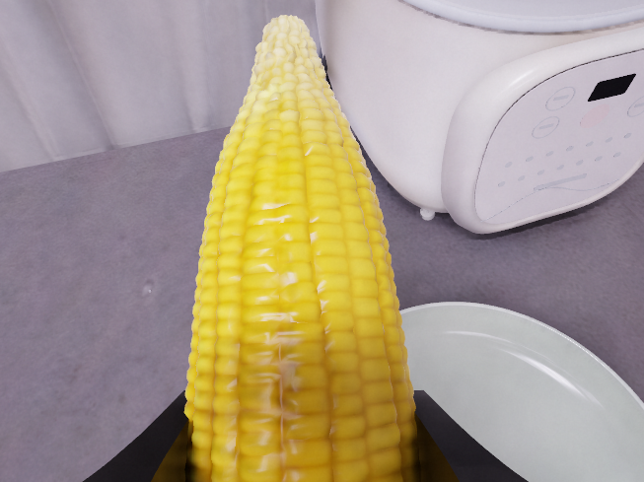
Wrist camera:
The direct distance between the yellow corn near (275, 233) and the spot at pixel (152, 95) works out to 366 millimetres.
Of the yellow corn near (275, 233) and the spot at pixel (47, 297), the one with the larger depth is the spot at pixel (47, 297).
Seen from the camera, the spot at pixel (155, 382) lies at a depth of 307 millimetres.
For the spot at pixel (243, 277) versus the spot at pixel (578, 88), the deeper object is the spot at pixel (578, 88).
